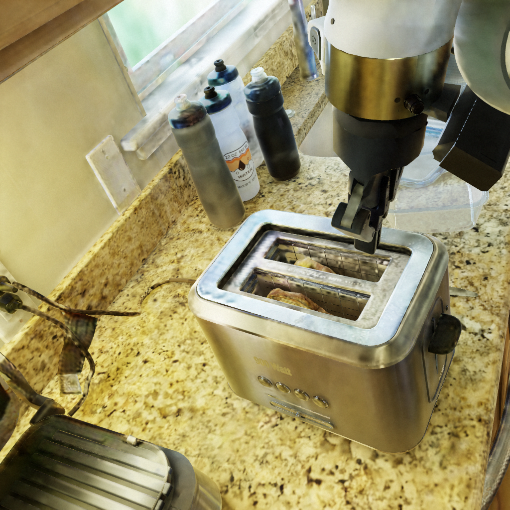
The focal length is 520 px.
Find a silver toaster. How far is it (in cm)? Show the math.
Location: (292, 371)
Edge pixels: (204, 270), (452, 360)
Size in the image = sqrt((452 - 204)^2 + (360 - 270)^2) = 264 px
Actual size ≈ 30.1 cm
Depth = focal length * actual size / size in the image = 520 * 30.1 / 264 = 59.3 cm
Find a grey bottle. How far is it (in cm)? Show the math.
Location: (223, 212)
Edge pixels: (192, 180), (228, 166)
Size in the image = sqrt((228 - 192)^2 + (180 - 166)^2) = 39 px
Actual size ≈ 7.0 cm
Depth = focal length * actual size / size in the image = 520 * 7.0 / 39 = 93.3 cm
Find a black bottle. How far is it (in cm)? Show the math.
Location: (270, 115)
Edge pixels: (258, 141), (293, 131)
Size in the image = sqrt((293 - 258)^2 + (141 - 131)^2) = 36 px
Actual size ≈ 7.2 cm
Depth = focal length * actual size / size in the image = 520 * 7.2 / 36 = 104.0 cm
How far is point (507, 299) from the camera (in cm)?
70.6
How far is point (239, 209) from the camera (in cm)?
98.5
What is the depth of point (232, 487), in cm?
61.3
